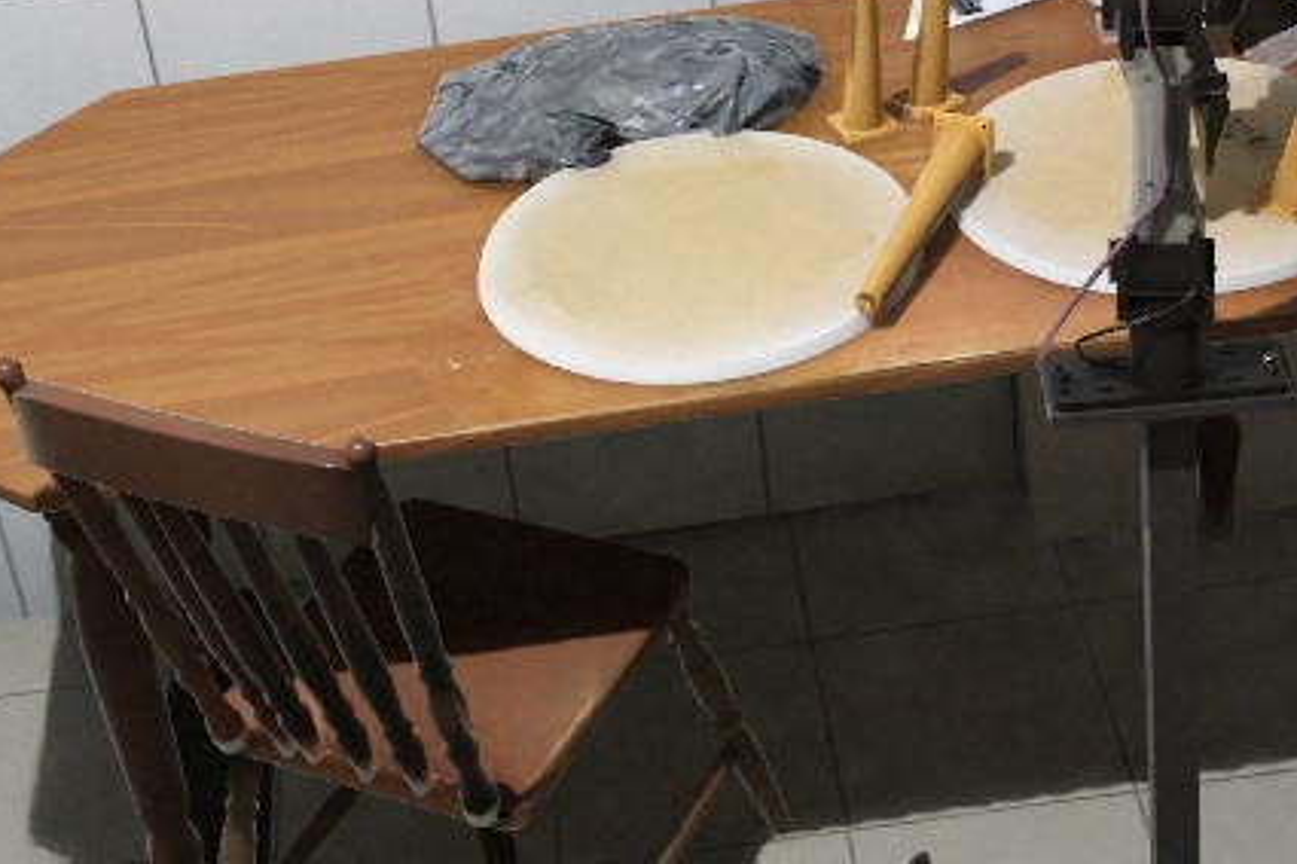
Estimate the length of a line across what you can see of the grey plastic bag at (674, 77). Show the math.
Real span ~ 45.0 cm
Edge pixels: (416, 146), (814, 41)
Span in pixels = sqrt((814 - 416)**2 + (146 - 41)**2) = 412 px
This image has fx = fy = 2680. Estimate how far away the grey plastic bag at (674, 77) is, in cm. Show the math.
Distance from the camera = focal length * real span / span in pixels = 2680 * 45.0 / 412 = 292.7 cm
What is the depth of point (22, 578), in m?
3.437
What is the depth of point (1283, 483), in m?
3.349
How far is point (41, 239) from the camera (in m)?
2.791
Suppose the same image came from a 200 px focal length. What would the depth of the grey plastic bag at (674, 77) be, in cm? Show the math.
Distance from the camera = focal length * real span / span in pixels = 200 * 45.0 / 412 = 21.8 cm
